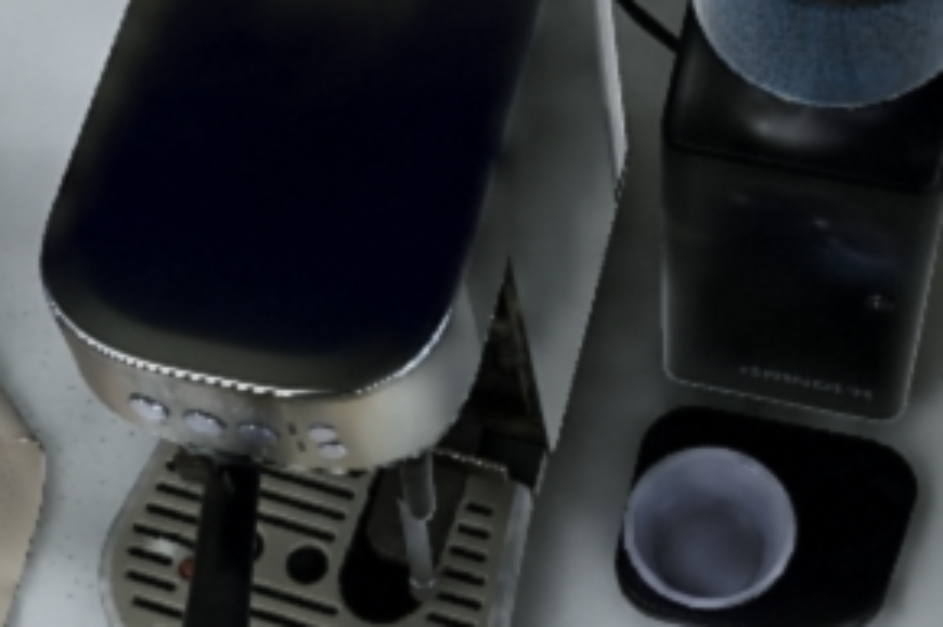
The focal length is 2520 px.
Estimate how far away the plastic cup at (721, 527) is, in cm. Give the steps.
Physical size ≈ 7.6 cm
Edges: (625, 527), (795, 527)
Size in pixels = 795 − 625 = 170 px
Distance = focal length × physical size / size in pixels = 2520 × 7.6 / 170 = 112.7 cm
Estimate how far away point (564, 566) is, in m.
1.179
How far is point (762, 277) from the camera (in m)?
1.095
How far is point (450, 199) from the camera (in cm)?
93.3
